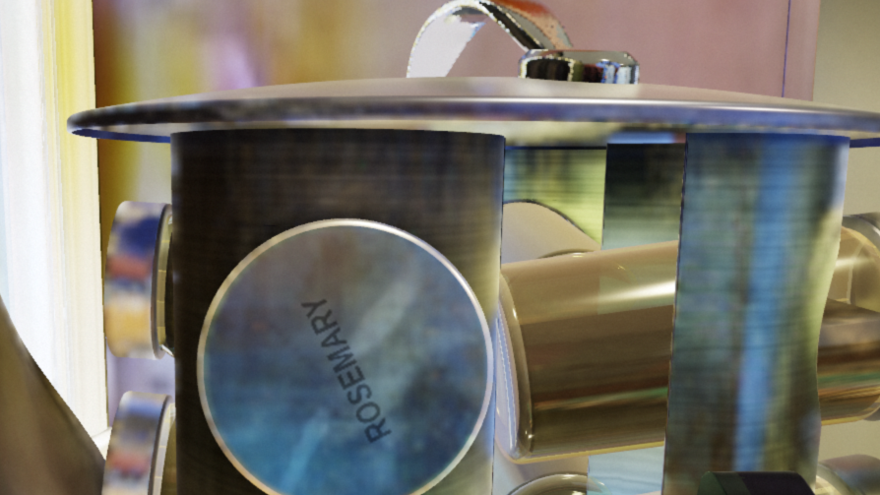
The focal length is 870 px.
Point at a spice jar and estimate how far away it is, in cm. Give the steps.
Position in the image: (372, 376)
Opposite edges: (196, 367), (493, 367)
Size in pixels = 493 - 196 = 297 px
True size ≈ 4.4 cm
Distance from the camera = focal length * true size / size in pixels = 870 * 4.4 / 297 = 12.9 cm
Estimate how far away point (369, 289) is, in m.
0.129
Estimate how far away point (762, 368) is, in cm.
15.9
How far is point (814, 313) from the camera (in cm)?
16.4
